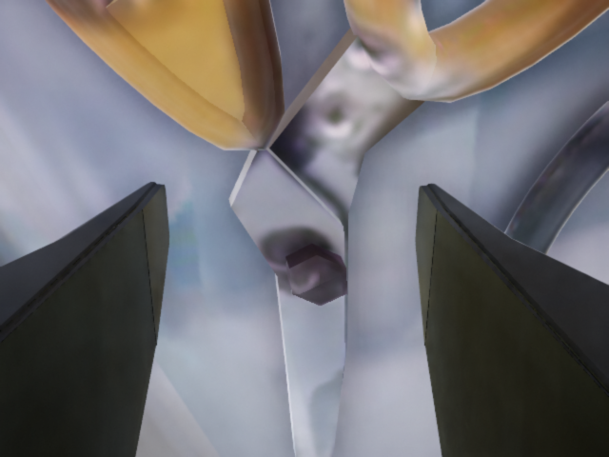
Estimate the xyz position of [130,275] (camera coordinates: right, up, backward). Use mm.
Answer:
(-26, -7, -77)

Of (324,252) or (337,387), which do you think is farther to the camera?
(337,387)

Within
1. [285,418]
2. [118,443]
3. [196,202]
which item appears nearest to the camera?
[118,443]

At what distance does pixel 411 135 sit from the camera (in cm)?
9.6

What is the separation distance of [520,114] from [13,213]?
0.321 feet

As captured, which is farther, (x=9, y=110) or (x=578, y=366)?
(x=9, y=110)

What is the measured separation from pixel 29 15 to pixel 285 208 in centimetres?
5.3

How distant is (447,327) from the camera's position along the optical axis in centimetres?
7.7

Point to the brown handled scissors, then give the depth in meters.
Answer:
[317,149], 0.086 meters

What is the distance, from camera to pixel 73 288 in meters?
0.06

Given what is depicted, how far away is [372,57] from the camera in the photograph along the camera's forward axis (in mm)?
76

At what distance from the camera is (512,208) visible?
0.341 ft

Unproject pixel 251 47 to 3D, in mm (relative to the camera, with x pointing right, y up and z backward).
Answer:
(-7, 25, -72)

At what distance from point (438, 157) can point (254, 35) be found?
0.04m

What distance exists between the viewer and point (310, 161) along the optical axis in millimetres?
87

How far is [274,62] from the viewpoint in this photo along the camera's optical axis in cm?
7.4

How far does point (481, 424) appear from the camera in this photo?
0.06 m
